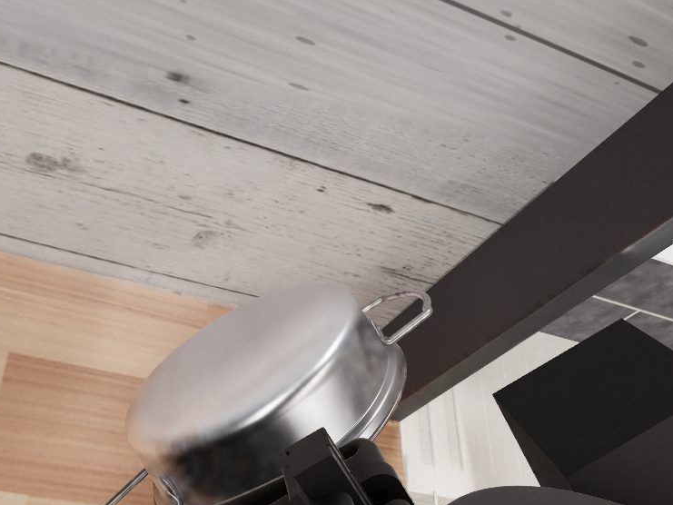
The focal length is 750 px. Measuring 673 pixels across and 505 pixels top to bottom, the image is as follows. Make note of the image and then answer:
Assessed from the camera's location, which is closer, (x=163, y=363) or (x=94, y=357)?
(x=163, y=363)

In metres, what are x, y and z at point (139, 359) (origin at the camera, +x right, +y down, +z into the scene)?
(-0.094, 0.051, 0.352)

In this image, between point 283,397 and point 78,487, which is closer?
point 283,397

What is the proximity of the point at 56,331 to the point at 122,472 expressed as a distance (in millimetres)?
72

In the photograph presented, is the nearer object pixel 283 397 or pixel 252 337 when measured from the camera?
pixel 283 397

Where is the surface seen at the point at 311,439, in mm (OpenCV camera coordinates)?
(-5, 36, 143)

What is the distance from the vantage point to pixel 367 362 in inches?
9.20

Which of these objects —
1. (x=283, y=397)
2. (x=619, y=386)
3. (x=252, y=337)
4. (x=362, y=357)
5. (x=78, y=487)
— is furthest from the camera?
(x=78, y=487)

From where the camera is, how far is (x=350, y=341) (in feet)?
0.750

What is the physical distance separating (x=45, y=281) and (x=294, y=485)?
255 millimetres

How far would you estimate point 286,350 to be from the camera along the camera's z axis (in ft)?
0.761

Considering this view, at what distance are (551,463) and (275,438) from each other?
0.118m

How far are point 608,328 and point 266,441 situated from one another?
0.116 meters

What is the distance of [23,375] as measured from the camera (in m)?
0.322

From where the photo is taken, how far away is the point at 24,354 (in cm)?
32.7

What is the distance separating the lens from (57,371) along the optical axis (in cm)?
33.0

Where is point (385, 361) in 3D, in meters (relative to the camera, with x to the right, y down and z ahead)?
(0.016, 0.036, 0.247)

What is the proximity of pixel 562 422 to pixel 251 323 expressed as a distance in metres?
0.167

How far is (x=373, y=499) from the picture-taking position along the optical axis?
0.513 feet

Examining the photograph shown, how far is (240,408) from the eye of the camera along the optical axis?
213 mm

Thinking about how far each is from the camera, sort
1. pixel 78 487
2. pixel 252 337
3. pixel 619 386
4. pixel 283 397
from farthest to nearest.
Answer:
pixel 78 487 → pixel 252 337 → pixel 283 397 → pixel 619 386

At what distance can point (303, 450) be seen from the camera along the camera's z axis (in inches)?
5.57

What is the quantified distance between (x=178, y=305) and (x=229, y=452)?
17.6cm
